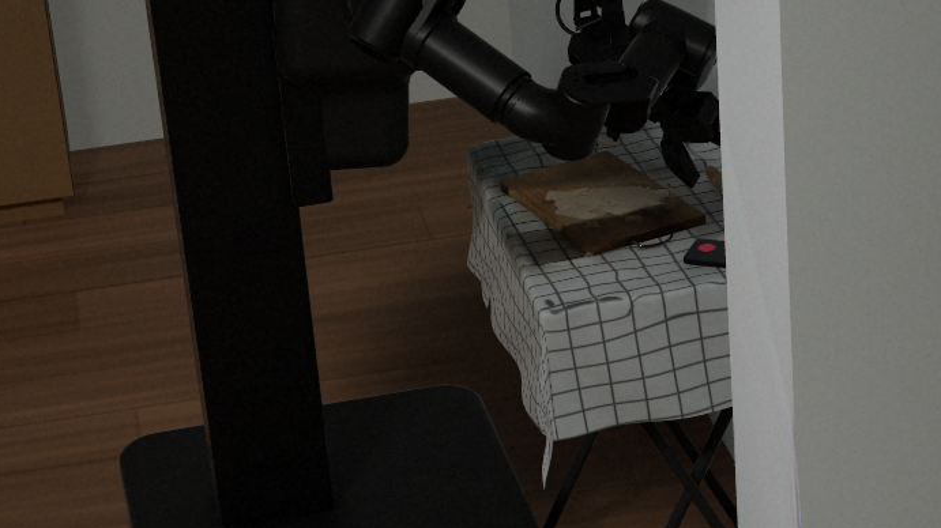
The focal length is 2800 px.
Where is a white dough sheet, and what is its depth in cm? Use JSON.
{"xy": [610, 198], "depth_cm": 432.9}
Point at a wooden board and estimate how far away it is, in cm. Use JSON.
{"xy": [597, 242], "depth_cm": 420.5}
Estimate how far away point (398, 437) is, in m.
4.606
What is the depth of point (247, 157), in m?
4.135
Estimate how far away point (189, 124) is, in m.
4.097
